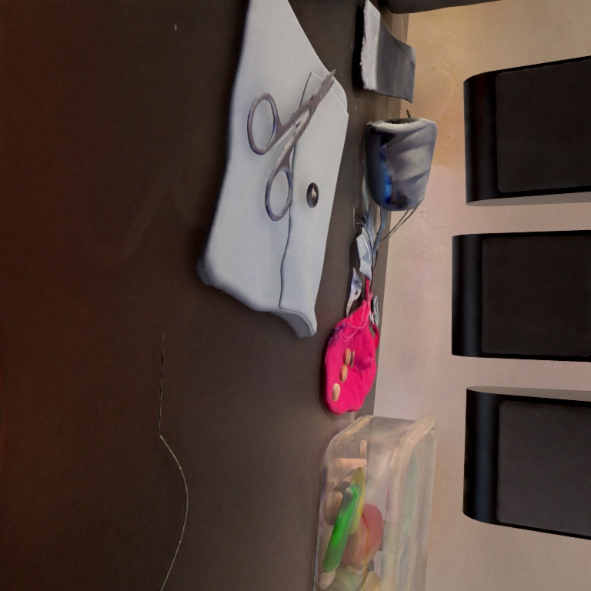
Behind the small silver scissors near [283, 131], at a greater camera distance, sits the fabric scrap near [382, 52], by 14 cm.
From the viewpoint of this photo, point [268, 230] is 30 cm away.
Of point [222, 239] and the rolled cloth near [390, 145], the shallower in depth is point [222, 239].
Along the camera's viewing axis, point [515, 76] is 14 cm out.
